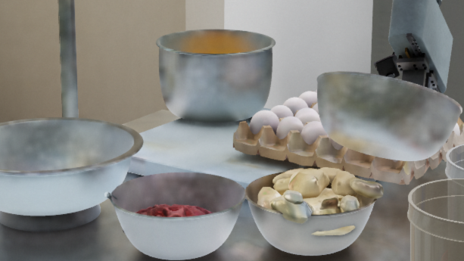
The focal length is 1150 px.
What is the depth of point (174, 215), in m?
1.437
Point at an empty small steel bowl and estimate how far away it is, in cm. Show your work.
Position in the image: (359, 107)
Edge pixels: (317, 100), (451, 133)
Size in pixels = √((451 - 317)² + (133 - 100)²) = 138 px
Actual size ≈ 16.3 cm
Depth = focal length × actual size / size in pixels = 1150 × 16.3 / 138 = 135.8 cm
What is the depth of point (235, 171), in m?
1.681
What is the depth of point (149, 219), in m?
1.375
